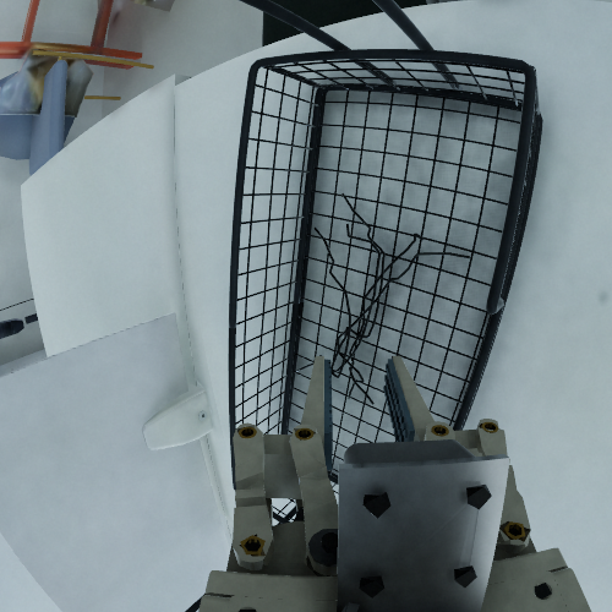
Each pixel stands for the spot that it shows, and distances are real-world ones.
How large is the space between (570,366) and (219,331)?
9.35 inches

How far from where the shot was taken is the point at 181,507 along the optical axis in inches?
12.15

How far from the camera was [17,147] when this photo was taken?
120.4 centimetres

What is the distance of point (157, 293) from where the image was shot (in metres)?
0.324

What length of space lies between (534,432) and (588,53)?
188 millimetres

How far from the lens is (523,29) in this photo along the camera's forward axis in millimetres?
117

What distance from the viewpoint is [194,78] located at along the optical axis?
0.239 m

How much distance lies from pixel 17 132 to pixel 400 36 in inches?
70.72

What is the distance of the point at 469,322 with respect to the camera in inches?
6.69

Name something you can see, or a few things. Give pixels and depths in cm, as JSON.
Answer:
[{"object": "white desk divider panel", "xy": [131, 470], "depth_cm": 26.4}, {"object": "black wire rack", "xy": [509, 241], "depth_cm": 10.1}]

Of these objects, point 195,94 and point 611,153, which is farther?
point 195,94

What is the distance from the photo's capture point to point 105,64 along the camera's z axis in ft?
4.461

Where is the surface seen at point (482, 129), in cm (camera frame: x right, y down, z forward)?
(7.9, -8.3, 14.4)

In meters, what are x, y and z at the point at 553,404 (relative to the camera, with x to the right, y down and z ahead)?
(0.122, 0.047, 0.150)

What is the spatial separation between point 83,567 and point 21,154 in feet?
5.693

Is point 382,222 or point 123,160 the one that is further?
point 123,160

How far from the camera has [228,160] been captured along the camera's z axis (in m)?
0.237

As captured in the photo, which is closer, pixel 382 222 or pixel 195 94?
pixel 382 222
